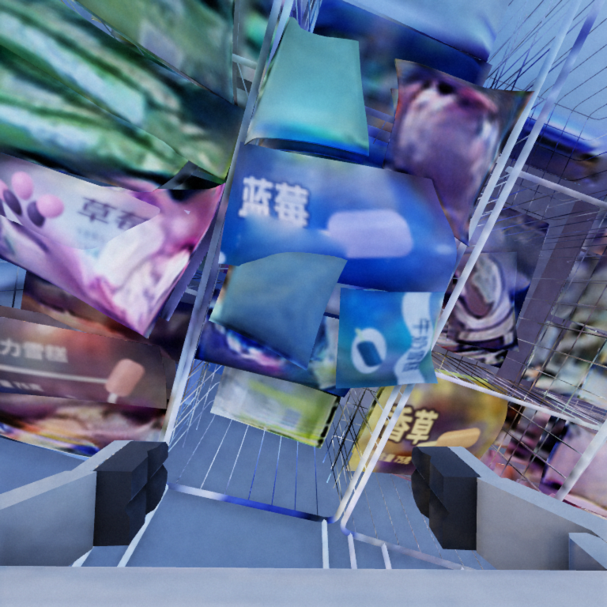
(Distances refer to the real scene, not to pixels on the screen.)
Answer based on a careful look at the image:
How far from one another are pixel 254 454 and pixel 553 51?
18.50 inches

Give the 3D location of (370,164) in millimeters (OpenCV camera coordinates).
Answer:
(58, -121, 218)

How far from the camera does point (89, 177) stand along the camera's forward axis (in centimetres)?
18.2

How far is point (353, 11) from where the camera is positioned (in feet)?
0.67

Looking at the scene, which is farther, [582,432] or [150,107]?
[582,432]

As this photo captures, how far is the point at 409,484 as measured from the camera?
0.38 meters

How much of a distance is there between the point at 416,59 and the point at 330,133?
0.12 metres

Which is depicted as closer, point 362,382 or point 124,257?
point 124,257

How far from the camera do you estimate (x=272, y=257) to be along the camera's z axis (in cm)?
17.2

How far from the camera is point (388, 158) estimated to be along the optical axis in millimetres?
158

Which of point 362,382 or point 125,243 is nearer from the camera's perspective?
point 125,243

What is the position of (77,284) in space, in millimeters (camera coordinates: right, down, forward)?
(-157, -13, 175)

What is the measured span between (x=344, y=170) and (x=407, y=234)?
5.4cm

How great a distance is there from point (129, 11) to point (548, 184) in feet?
1.05

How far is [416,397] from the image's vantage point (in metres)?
0.28

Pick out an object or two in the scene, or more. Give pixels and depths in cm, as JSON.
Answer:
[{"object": "wire freezer basket", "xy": [561, 79], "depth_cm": 17.0}, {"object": "chocolate ice cream packet", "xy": [136, 364], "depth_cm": 22.2}]

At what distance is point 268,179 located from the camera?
16.0 cm

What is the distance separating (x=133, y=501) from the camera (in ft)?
0.21
